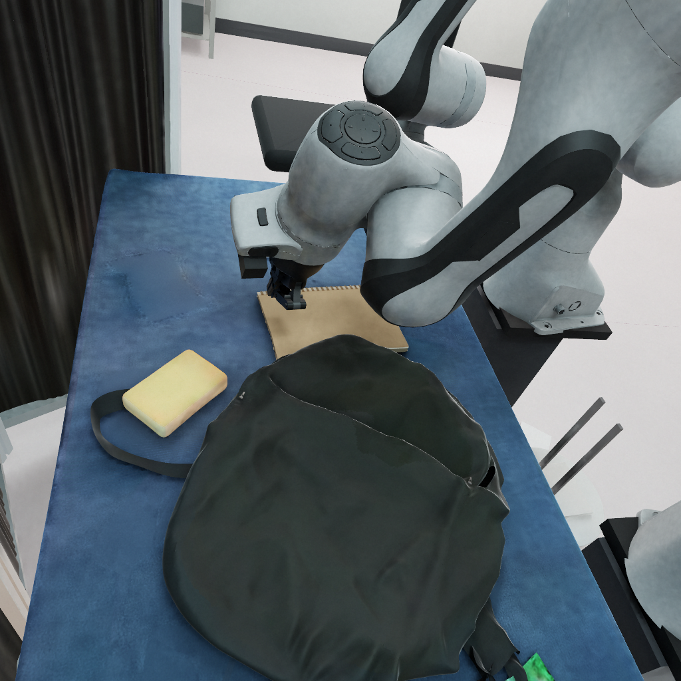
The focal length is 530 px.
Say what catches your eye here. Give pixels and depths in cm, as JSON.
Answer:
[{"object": "yellow block", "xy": [177, 388], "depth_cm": 63.7}, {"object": "black backpack", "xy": [352, 509], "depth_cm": 56.2}]

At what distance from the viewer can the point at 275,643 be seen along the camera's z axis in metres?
0.469

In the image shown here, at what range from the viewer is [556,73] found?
13.33 inches

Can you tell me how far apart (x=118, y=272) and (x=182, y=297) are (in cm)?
10.5

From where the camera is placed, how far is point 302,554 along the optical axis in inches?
20.47

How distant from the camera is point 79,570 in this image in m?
0.503

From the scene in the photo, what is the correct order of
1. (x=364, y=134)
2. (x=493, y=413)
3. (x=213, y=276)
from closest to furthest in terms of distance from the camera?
(x=364, y=134) → (x=493, y=413) → (x=213, y=276)

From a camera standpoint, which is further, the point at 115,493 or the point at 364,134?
the point at 115,493

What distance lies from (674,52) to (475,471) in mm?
447

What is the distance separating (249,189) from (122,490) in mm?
643

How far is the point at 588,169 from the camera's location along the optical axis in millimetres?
353

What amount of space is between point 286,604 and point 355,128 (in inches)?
16.80

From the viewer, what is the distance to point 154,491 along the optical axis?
57.2cm

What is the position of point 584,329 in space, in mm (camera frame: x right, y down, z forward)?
(420, -19, 914)

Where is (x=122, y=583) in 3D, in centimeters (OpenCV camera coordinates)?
(-20.8, 23.1, 50.4)

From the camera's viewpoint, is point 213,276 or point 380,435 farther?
point 213,276

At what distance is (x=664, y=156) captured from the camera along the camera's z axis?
62.7 cm

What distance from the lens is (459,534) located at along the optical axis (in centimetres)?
56.0
